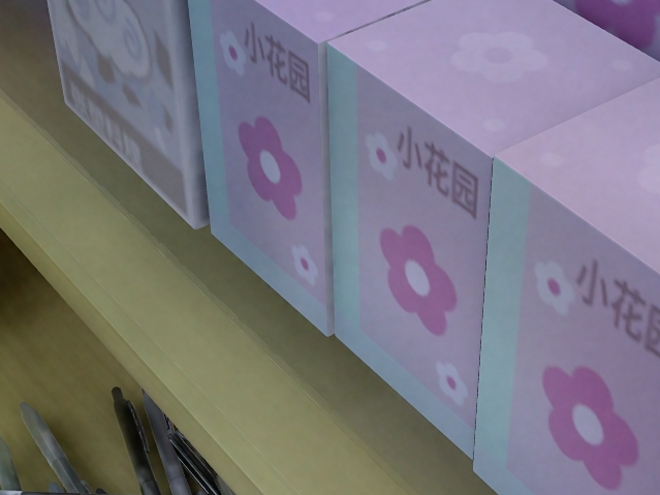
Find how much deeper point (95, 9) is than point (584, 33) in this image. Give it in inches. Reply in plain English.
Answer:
Point (95, 9) is farther by 4.6 inches.
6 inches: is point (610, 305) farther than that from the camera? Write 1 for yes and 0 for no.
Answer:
1
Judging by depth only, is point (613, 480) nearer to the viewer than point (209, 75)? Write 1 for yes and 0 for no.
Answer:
1
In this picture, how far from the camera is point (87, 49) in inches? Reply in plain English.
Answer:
It's 21.8 inches away.
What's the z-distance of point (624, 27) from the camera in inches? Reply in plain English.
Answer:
It's 17.1 inches away.
